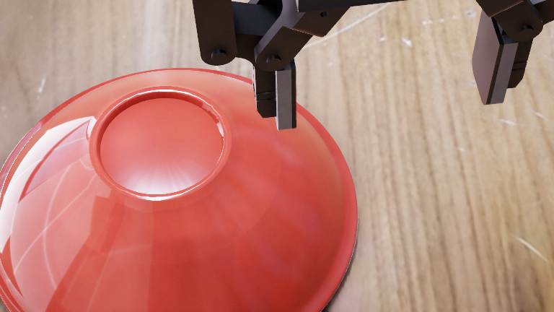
Query: Find which of the surface at (269, 60) and the surface at (143, 205) lies farther from the camera.
Result: surface at (143, 205)
Query: please estimate depth for the surface at (519, 221)
In mm, please. Just the number.
Result: 532
Query: How far does the camera sit from the surface at (381, 217) (mm)? Just the number.
Result: 534
Query: Is the surface at (504, 163) at less than 1300 mm from the camera?
Result: yes
